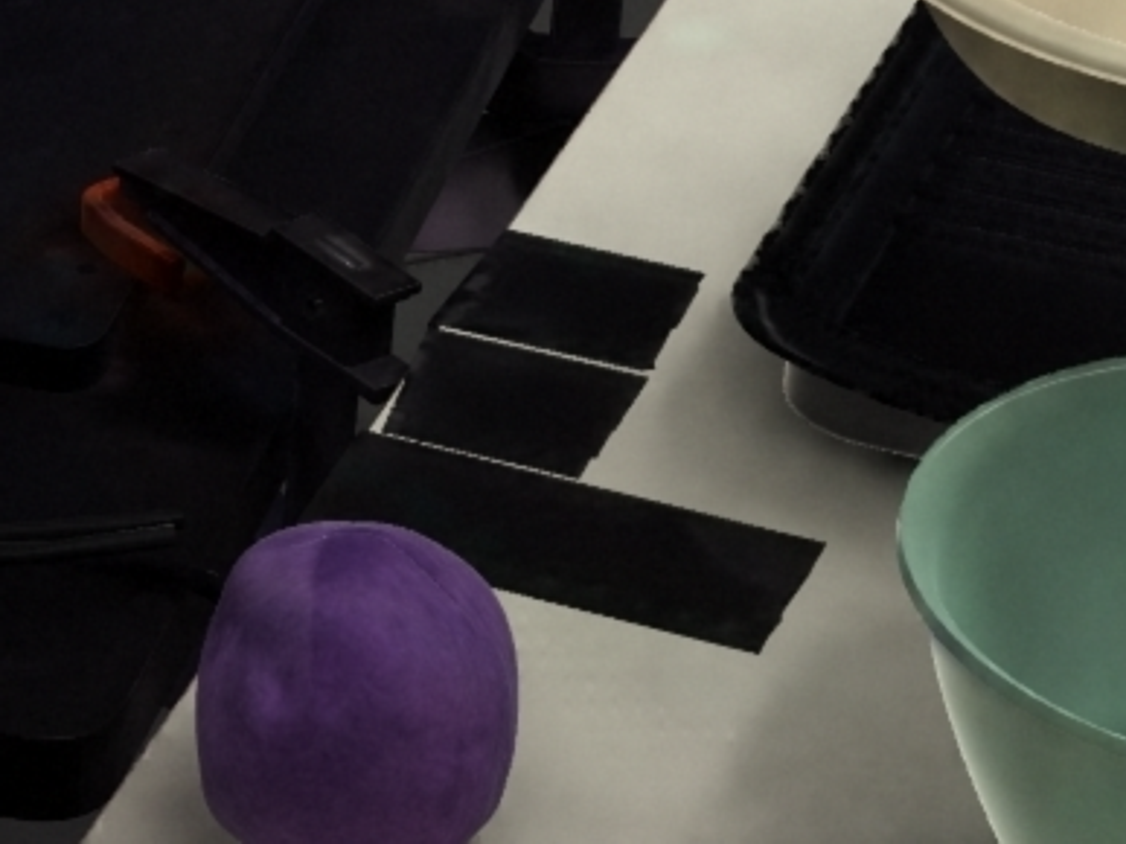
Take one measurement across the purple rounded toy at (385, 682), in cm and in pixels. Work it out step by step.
Actual size ≈ 6.4 cm
Opposite edges: (197, 682), (517, 682)
Apparent size = 517 - 197 = 320 px
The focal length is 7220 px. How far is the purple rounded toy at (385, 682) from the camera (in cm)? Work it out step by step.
Depth = focal length · actual size / apparent size = 7220 · 6.4 / 320 = 144.4 cm
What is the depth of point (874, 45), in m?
1.797
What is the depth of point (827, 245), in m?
1.647
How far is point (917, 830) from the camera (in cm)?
148.7
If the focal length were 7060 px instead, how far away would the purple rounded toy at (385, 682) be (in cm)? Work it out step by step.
Depth = focal length · actual size / apparent size = 7060 · 6.4 / 320 = 141.2 cm
